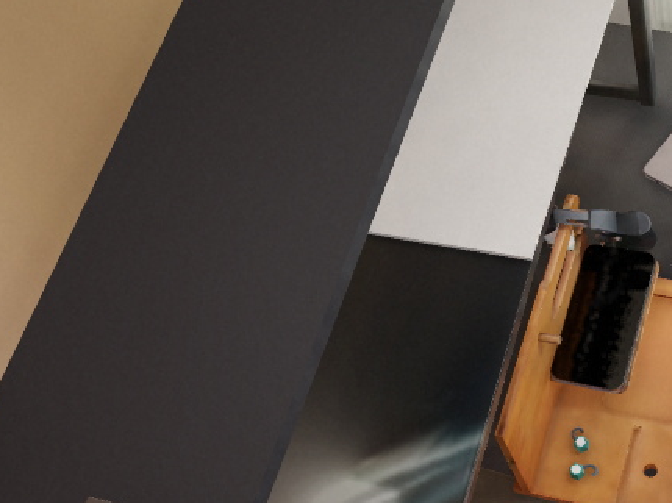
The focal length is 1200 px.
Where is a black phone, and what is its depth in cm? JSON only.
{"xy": [604, 360], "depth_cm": 123.7}
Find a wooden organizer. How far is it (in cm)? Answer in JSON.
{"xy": [527, 439], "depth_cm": 120.8}
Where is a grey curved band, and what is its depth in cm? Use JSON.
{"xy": [630, 227], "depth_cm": 122.7}
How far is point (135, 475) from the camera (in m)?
0.750
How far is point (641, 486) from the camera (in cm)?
123.9
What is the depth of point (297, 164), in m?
0.827
